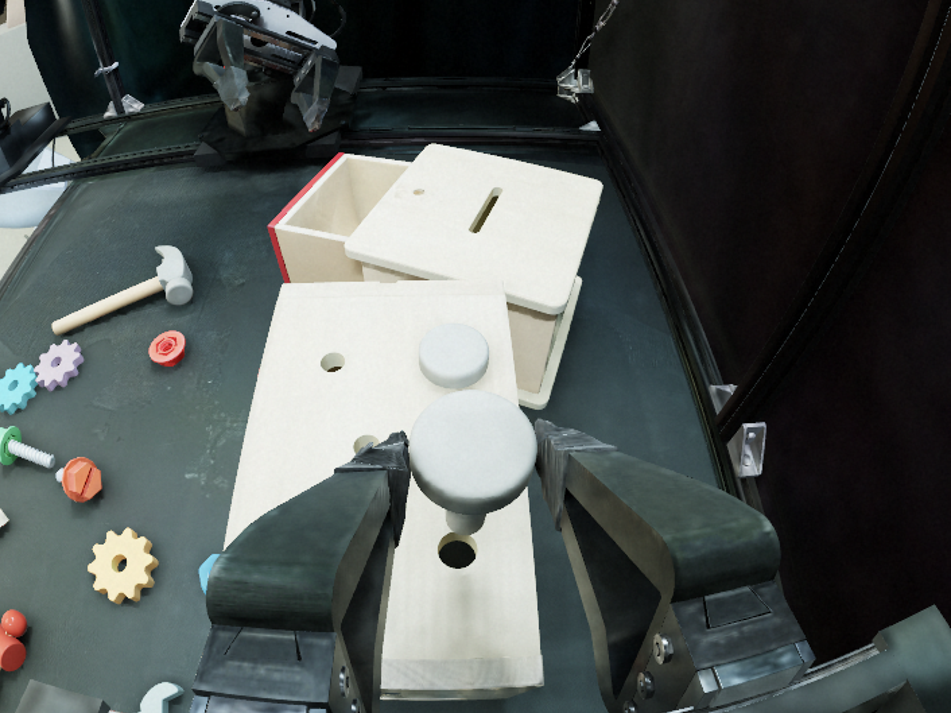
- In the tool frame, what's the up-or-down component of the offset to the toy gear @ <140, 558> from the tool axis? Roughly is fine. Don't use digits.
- seven inches down
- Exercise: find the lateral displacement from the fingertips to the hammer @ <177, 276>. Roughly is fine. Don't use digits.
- ten inches left
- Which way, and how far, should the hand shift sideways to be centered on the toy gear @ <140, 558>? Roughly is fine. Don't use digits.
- eight inches left
